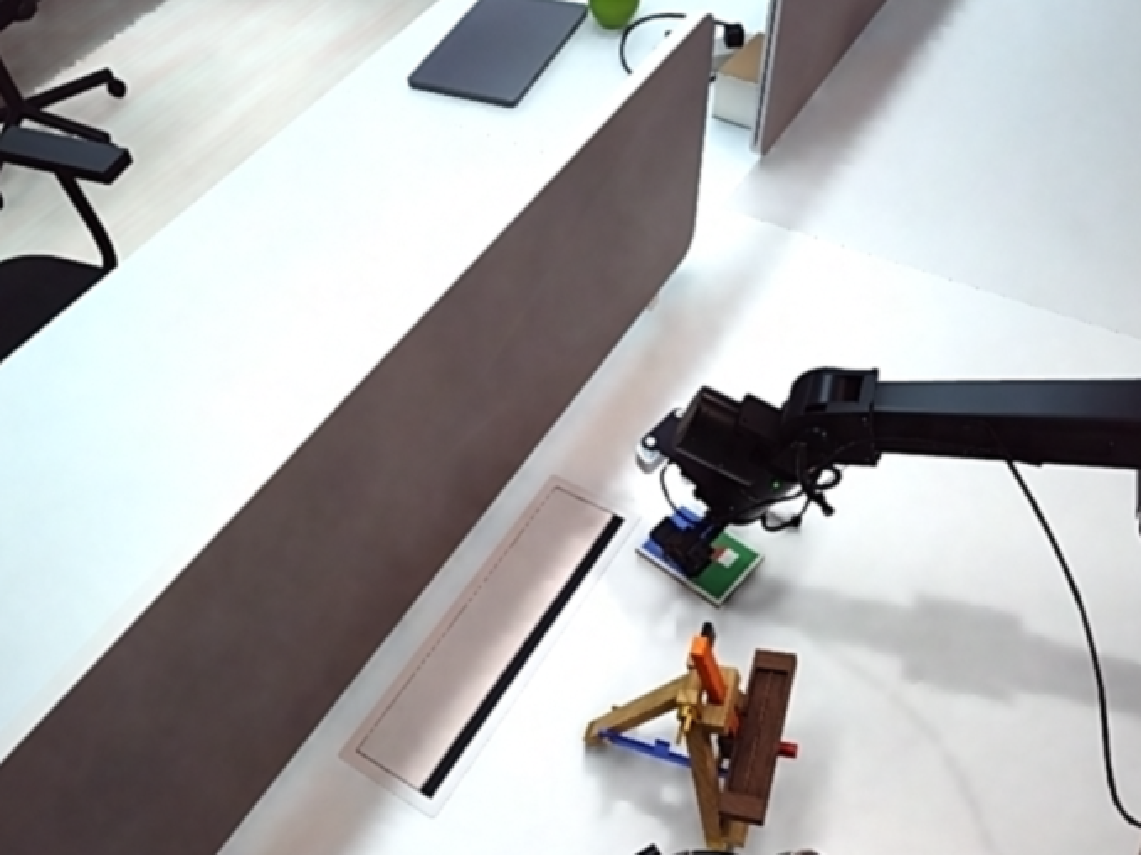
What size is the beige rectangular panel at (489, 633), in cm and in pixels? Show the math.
Real span ≈ 36.6 cm
Edge pixels: (387, 770), (589, 502)
Apparent span = sqrt((589 - 387)^2 + (770 - 502)^2) = 336 px
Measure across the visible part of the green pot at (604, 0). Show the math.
Real span ≈ 8.6 cm
Edge pixels: (588, 0), (640, 0)
Apparent span = 640 - 588 = 52 px
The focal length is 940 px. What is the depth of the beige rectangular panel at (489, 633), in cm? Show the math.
Distance = focal length * real span / apparent span = 940 * 36.6 / 336 = 102.4 cm
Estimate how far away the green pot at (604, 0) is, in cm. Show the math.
Distance = focal length * real span / apparent span = 940 * 8.6 / 52 = 155.5 cm
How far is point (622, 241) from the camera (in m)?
1.03
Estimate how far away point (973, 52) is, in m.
1.47
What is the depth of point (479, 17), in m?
1.62
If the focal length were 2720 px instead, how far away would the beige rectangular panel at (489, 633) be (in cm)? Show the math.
Distance = focal length * real span / apparent span = 2720 * 36.6 / 336 = 296.3 cm
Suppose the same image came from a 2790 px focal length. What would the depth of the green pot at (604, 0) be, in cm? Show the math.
Distance = focal length * real span / apparent span = 2790 * 8.6 / 52 = 461.4 cm
